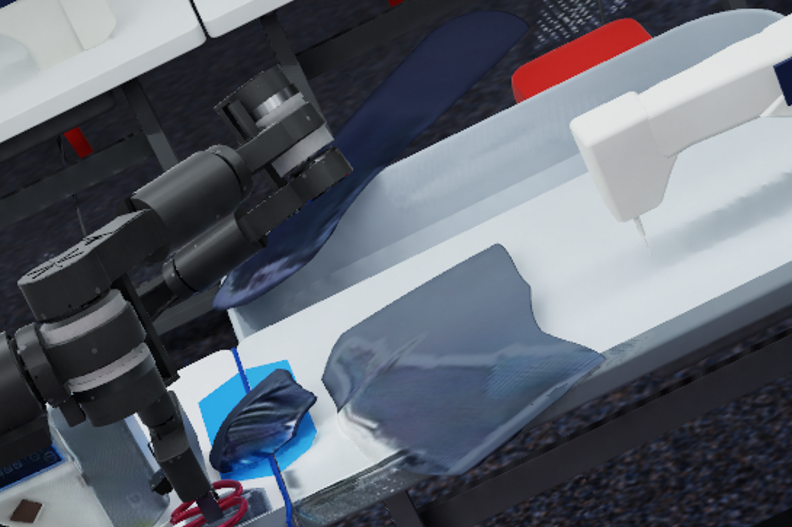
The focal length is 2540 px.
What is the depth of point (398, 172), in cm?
402.8
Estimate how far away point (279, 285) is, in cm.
403.7
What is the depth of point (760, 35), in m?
3.362
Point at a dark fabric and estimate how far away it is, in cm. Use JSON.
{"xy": [236, 443], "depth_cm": 342.8}
